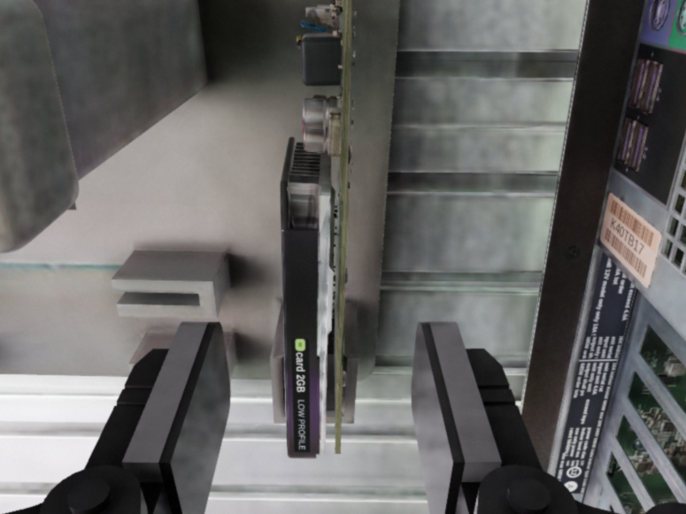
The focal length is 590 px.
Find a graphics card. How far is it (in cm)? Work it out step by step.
Position in the image: (310, 378)
Edges: (307, 459), (320, 4)
Apparent size = sqrt((320 - 307)^2 + (459 - 4)^2) = 455 px
Physical size: about 12.6 cm
Distance from the camera = focal length * physical size / apparent size = 590 * 12.6 / 455 = 16.3 cm
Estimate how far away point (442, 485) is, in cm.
8.8
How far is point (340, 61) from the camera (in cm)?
13.3
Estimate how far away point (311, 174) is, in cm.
14.8
